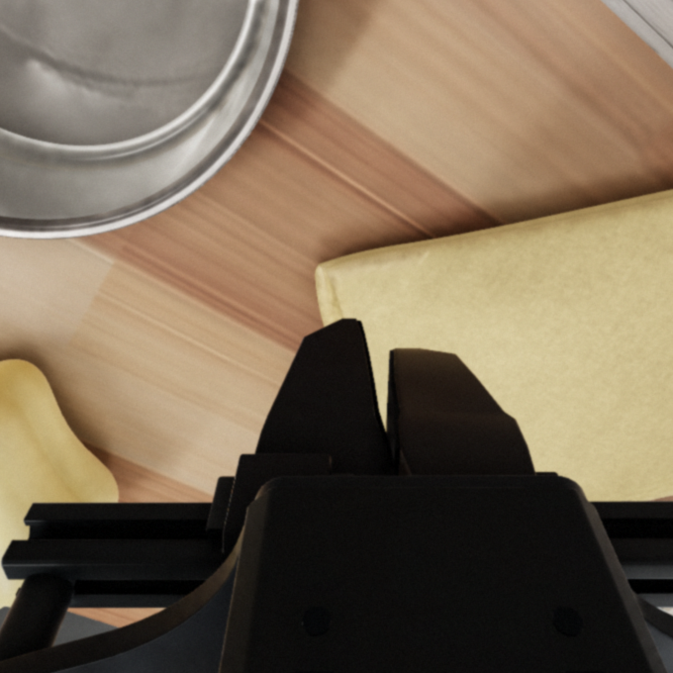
Looking at this photo, what's the depth of the spot at pixel column 125, row 77?
About 12.9 cm from the camera.

Looking at this photo, what's the depth of the spot at pixel column 0, row 550?
About 14.7 cm from the camera.

Looking at this photo, what's the depth of the spot at pixel column 15, row 606?
About 7.7 cm from the camera.

Looking at this photo, what's the depth of the spot at pixel column 372, row 442?
About 9.1 cm from the camera.

Looking at this photo, what's the depth of the spot at pixel column 54, row 136?
About 13.5 cm from the camera.

Looking at this photo, what's the depth of the spot at pixel column 453, row 341?
About 16.1 cm from the camera.

The spot at pixel column 372, row 442 to the spot at pixel column 15, row 606, how far?
About 5.0 cm.

